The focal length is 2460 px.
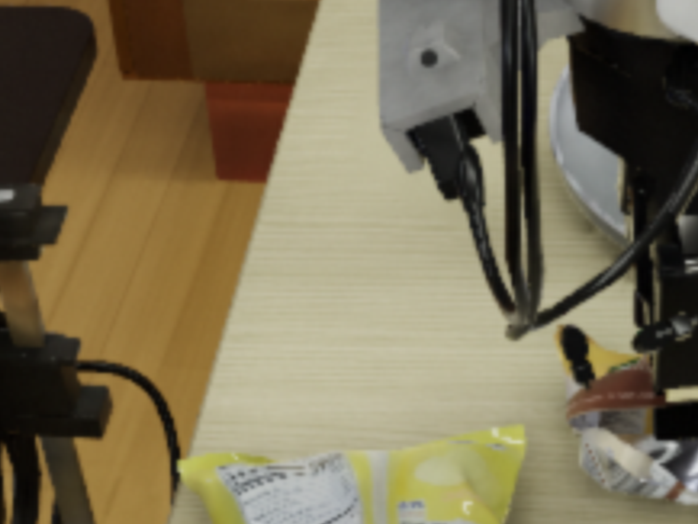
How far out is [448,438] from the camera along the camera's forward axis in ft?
3.076

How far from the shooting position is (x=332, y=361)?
1002mm

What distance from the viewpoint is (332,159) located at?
111.9 cm

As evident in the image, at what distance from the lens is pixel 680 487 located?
0.911 meters

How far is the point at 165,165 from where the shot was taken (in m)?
2.380

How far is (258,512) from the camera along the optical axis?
88.0 cm

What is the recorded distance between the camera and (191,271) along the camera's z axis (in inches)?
88.24

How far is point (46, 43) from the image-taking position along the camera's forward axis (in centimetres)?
110.7

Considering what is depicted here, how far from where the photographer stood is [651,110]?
2.663ft

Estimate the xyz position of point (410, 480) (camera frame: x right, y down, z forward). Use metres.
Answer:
(0.022, 0.079, 0.888)
